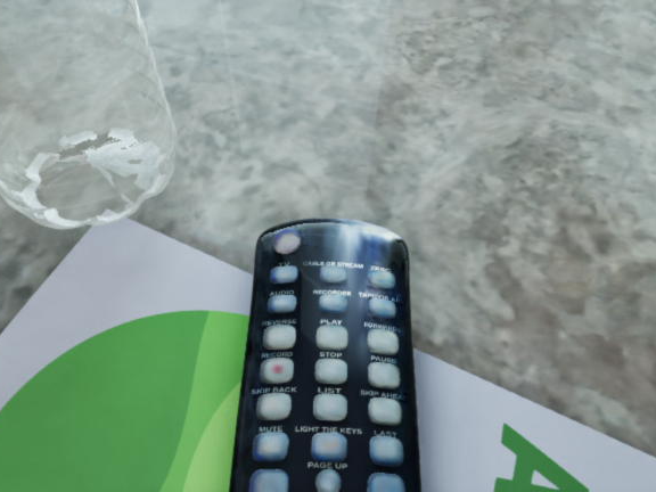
Operator: Tell me how far into the scene the black remote control at (350, 327) sits, measured from the camera. In mm, please.
Robot: 162
Operator: If you stretched a string from the point at (433, 204) straight to the black remote control at (350, 327), how long would it be (mm)?
Robot: 75
Operator: In three-dimensional space, how far apart are the point at (486, 178) and the point at (476, 275) (mm)?
Robot: 43
Operator: I need to know: is the point at (486, 178) nearer the camera than the point at (379, 371) is? Yes or no?
Robot: No.
Operator: Check which of the point at (433, 204) and the point at (292, 70) is farther from the camera.
Robot: point at (292, 70)
Operator: Not the pixel distance, the real one: how far is the point at (591, 296) from the point at (379, 371) (mm)?
Robot: 90
Operator: Need depth of the point at (591, 296) from the camera. In mm, please.
Robot: 199
